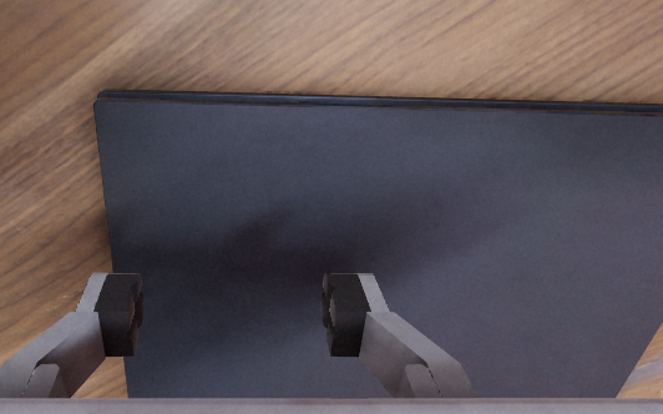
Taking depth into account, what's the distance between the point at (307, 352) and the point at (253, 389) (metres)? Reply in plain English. It's about 0.045m.
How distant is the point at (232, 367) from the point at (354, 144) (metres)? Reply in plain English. It's about 0.157m.
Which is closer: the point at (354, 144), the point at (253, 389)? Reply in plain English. Closer: the point at (354, 144)
